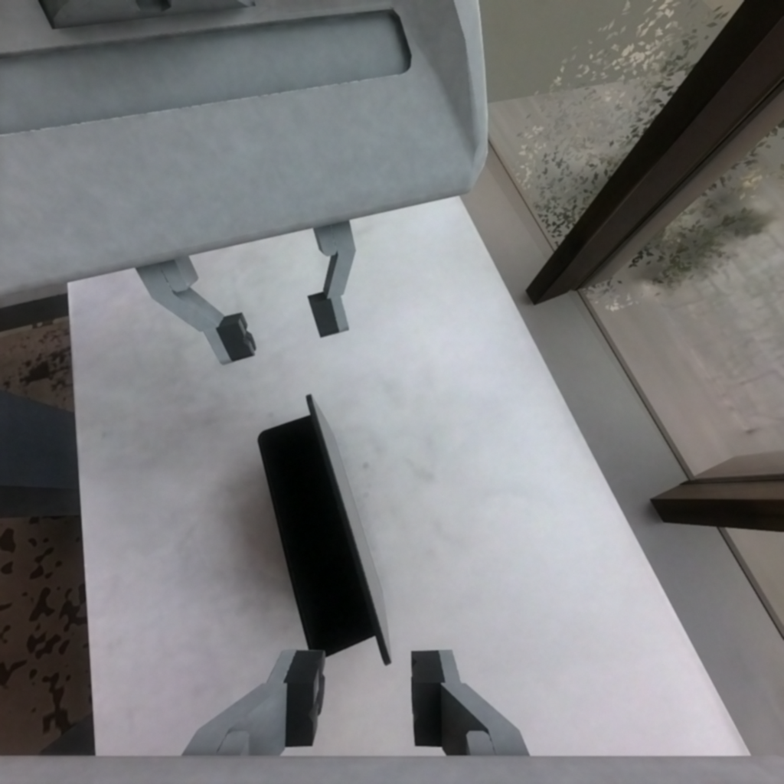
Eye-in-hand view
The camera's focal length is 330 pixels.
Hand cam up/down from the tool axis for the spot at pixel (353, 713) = down
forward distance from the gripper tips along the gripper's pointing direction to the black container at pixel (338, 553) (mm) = 125
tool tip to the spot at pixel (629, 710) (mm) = 237
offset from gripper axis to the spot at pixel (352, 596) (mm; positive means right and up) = -20, -36
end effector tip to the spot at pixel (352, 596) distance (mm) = 127
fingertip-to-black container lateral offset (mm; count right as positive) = -31
